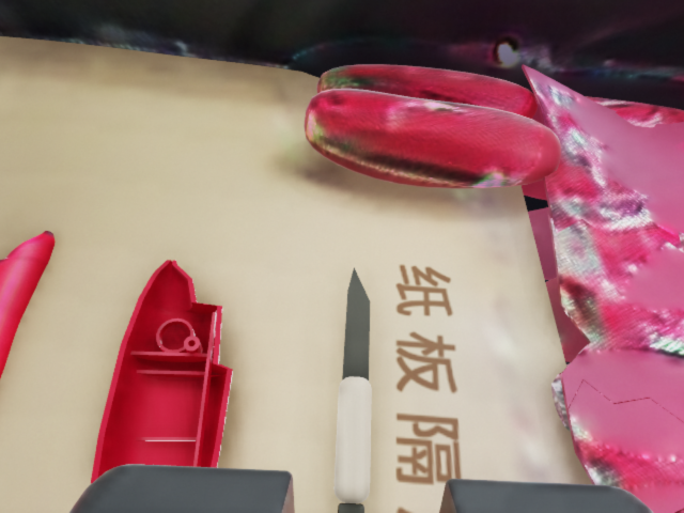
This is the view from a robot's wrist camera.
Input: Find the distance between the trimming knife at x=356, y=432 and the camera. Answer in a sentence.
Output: It's 146 millimetres away.
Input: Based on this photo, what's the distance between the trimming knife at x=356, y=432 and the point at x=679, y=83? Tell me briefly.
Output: Just about 271 millimetres.
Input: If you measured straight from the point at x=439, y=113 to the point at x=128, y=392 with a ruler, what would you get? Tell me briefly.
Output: Around 178 millimetres, point to point.
